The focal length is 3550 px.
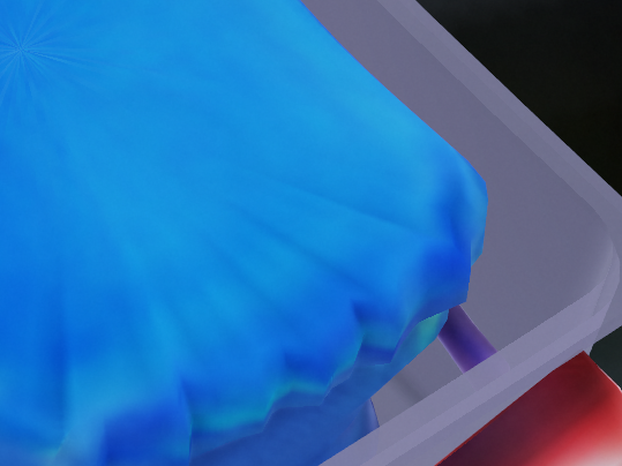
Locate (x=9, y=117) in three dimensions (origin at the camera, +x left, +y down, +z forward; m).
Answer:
(0.051, -0.019, 0.596)

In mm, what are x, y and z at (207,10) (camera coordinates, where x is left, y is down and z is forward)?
(18, -38, 612)

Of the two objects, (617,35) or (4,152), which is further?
(617,35)

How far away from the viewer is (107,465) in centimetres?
56.7

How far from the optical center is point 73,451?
563 millimetres

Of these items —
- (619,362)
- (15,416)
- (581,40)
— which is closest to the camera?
(15,416)

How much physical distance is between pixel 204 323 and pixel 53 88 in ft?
0.178

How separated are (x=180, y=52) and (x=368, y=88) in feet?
0.107

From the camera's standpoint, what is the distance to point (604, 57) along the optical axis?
722 millimetres

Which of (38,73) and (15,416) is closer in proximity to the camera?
(15,416)

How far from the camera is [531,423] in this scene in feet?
1.894

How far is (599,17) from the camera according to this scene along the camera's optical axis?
0.728m

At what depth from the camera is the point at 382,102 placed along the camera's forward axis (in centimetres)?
60.4

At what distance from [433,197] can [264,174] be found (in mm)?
28

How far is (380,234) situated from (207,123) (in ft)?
0.119

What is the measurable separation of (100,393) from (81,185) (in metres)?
0.041

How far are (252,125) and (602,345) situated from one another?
113mm

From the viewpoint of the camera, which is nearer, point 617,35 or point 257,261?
point 257,261

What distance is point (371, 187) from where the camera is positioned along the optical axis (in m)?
0.592

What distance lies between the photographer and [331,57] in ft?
1.999

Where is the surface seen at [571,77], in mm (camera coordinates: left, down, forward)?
(-53, -31, 718)

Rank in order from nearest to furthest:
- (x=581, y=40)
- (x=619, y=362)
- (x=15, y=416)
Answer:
(x=15, y=416) → (x=619, y=362) → (x=581, y=40)

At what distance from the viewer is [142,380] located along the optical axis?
0.566 m
